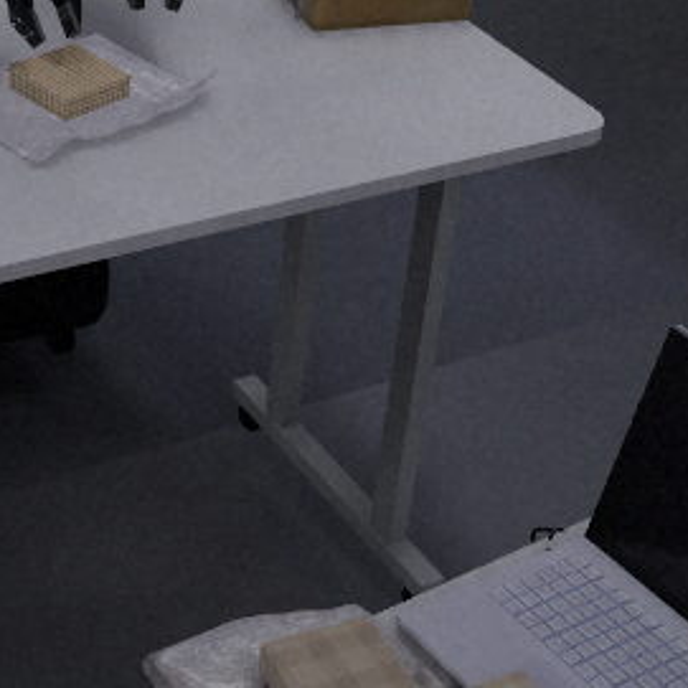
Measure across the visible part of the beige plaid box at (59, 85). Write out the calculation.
Real size ≈ 11.2 cm
Endpoints: (25, 97), (116, 67)
Size in the image = √((116 - 25)² + (97 - 67)²) = 96 px
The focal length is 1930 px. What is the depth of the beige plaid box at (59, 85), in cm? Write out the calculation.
Distance = focal length · real size / size in the image = 1930 · 11.2 / 96 = 225.2 cm
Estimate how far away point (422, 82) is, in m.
2.357
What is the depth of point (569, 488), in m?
2.983
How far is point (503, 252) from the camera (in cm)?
358.7
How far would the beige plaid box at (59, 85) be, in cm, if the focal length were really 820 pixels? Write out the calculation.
Distance = focal length · real size / size in the image = 820 · 11.2 / 96 = 95.7 cm
